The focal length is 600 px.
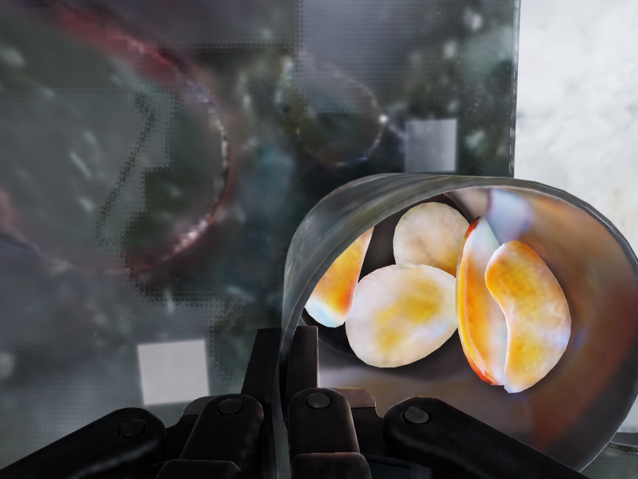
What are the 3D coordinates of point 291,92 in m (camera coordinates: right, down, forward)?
(-0.011, -0.057, 0.230)

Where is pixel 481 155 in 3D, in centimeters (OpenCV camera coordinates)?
(6.7, -3.5, 24.8)

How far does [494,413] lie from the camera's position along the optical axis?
196 mm

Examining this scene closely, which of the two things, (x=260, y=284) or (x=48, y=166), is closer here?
(x=48, y=166)

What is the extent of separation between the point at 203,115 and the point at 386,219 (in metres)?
0.081

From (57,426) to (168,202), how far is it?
0.110 metres

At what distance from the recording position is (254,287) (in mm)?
250

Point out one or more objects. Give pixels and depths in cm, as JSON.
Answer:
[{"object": "orange curved scrap", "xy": [511, 284], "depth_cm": 19.1}]

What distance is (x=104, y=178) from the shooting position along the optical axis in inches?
9.03

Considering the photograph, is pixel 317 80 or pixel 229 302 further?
pixel 229 302

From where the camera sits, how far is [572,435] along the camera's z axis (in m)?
0.174

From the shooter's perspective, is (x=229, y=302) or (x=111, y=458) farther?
(x=229, y=302)

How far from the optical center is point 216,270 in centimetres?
24.6

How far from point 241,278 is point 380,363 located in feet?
0.220

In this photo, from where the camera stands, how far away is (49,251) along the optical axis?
0.769ft

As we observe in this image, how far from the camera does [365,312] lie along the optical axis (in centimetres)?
22.3

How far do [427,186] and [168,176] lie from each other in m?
0.125

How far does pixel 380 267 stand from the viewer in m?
0.226
